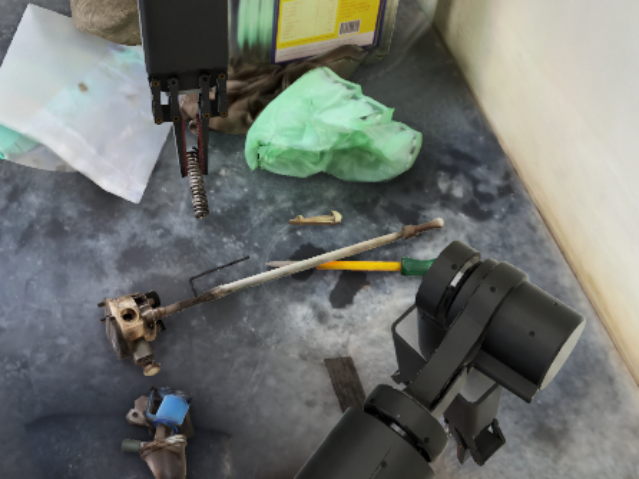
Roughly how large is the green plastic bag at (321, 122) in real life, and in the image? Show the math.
Physical size ≈ 20.3 cm
Edges: (257, 117), (421, 132)
Size in pixels = √((421 - 257)² + (132 - 117)²) = 165 px
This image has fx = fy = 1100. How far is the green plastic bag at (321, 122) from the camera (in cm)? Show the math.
Depth = focal length × physical size / size in pixels = 1100 × 20.3 / 165 = 135.3 cm
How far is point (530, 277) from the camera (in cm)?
126.3
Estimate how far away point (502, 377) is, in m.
0.735
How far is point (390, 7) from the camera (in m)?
1.404
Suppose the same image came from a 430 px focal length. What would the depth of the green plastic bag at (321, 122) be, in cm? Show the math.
Depth = focal length × physical size / size in pixels = 430 × 20.3 / 165 = 52.9 cm
